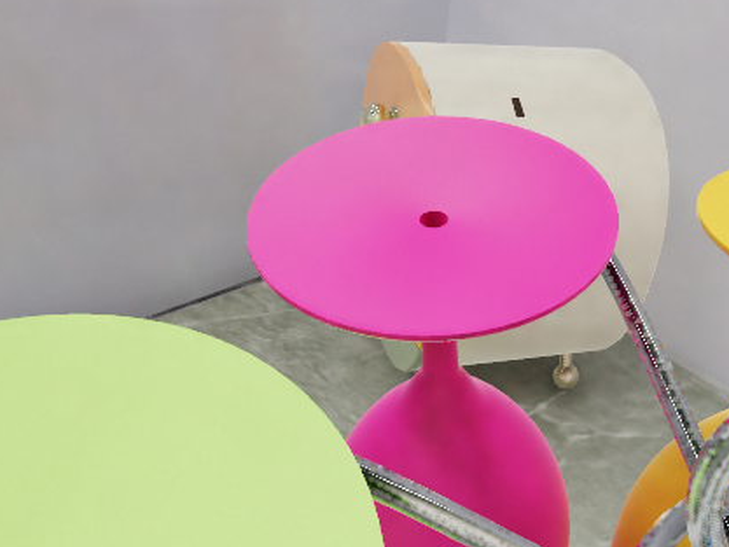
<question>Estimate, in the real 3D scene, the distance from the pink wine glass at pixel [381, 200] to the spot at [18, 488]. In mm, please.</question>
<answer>92</answer>
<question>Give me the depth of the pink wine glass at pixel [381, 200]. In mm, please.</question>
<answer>159</answer>
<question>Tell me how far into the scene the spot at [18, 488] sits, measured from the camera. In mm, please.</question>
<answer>87</answer>
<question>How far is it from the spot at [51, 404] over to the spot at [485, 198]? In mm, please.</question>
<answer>94</answer>
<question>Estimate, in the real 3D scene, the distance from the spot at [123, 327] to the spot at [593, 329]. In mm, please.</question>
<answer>476</answer>
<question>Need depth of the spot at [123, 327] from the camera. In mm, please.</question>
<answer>102</answer>
